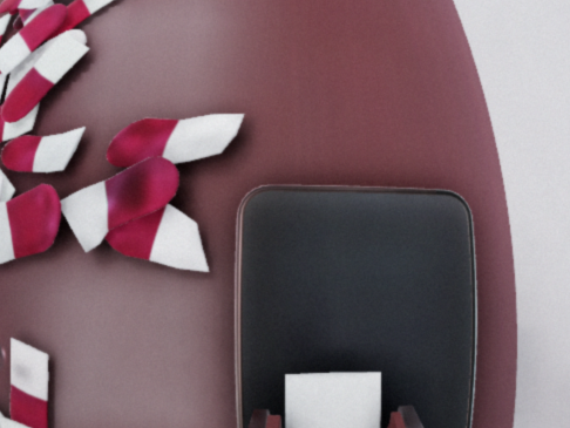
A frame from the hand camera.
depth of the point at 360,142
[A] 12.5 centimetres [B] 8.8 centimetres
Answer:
[A] 12.5 centimetres
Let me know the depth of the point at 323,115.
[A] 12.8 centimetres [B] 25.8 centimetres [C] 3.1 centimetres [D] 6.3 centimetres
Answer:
[A] 12.8 centimetres
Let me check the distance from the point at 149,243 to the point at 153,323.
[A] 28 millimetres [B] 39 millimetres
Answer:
[A] 28 millimetres
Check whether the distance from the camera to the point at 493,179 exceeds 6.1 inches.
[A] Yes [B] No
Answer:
[B] No
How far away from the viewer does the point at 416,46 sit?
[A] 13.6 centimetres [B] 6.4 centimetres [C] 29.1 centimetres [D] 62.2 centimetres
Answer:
[A] 13.6 centimetres
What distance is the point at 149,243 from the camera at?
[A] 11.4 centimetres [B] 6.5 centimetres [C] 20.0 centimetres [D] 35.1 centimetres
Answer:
[A] 11.4 centimetres
